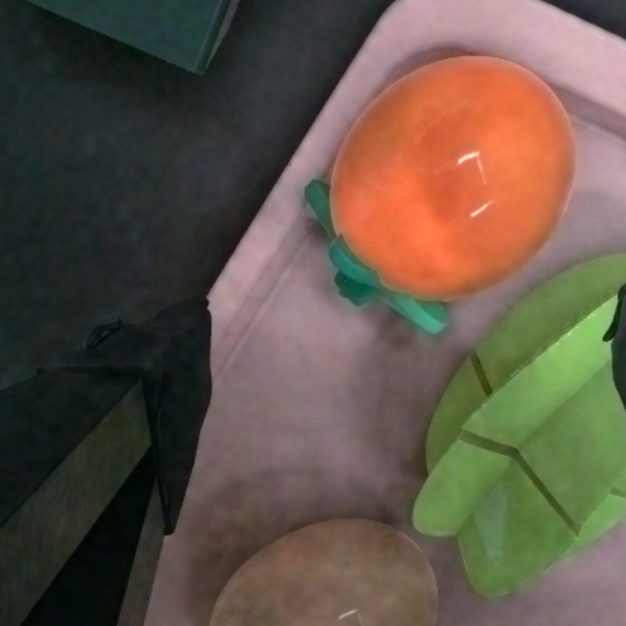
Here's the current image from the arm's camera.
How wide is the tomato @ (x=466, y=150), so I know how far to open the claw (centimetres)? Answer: Around 4.8 cm
